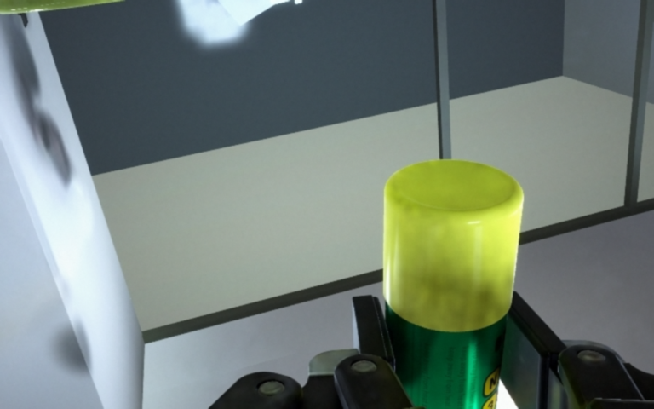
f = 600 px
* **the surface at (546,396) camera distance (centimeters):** 13
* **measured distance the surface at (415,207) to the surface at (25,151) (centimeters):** 198
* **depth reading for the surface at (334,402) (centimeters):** 12
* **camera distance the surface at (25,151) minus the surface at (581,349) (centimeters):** 172
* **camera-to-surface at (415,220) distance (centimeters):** 12
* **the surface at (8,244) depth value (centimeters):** 177
